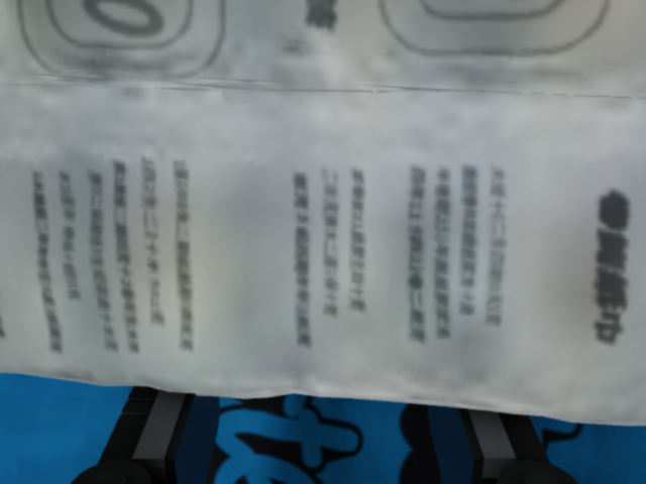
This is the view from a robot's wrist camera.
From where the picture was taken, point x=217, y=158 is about four inches away.
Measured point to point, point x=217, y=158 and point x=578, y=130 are two inches apart.
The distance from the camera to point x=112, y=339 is five inches.
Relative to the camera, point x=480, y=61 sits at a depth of four inches.
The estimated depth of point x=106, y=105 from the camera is four inches.
